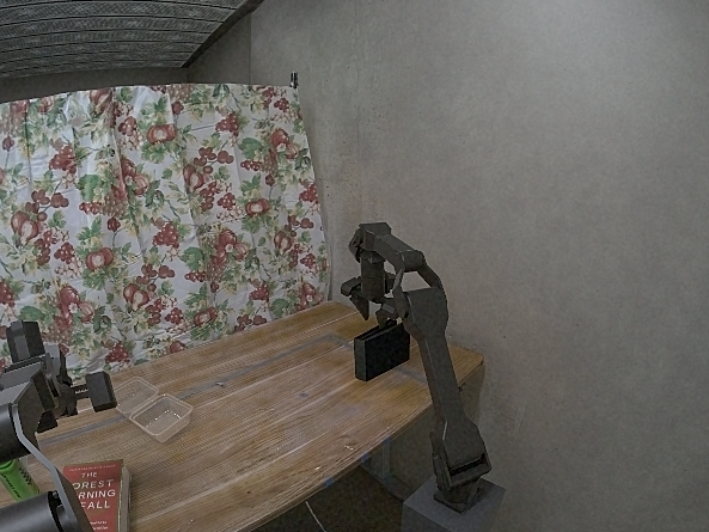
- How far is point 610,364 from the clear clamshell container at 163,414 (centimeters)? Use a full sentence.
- In the real scene, point 610,364 and the clear clamshell container at 163,414 are separated by 115 centimeters, point to point.
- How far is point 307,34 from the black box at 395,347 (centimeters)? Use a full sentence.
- In the real scene, point 307,34 and the black box at 395,347 are separated by 134 centimeters, point to point.
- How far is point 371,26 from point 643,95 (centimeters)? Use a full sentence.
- In the real scene, point 371,26 and point 643,95 are separated by 92 centimeters, point to point.
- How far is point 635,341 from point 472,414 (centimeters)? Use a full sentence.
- In the real scene, point 635,341 and point 472,414 are separated by 61 centimeters, point to point.
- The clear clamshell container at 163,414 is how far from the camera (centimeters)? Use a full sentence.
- In camera coordinates, the clear clamshell container at 163,414 has a depth of 76 centimeters.
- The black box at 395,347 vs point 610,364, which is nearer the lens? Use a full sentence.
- Of the black box at 395,347 and point 610,364, the lower depth value goes to point 610,364.
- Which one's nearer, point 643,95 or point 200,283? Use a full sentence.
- Comparing point 643,95 with point 200,283, the nearer to the camera is point 643,95.
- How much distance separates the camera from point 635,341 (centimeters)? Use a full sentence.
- The camera depth at point 635,341 is 66 centimeters.
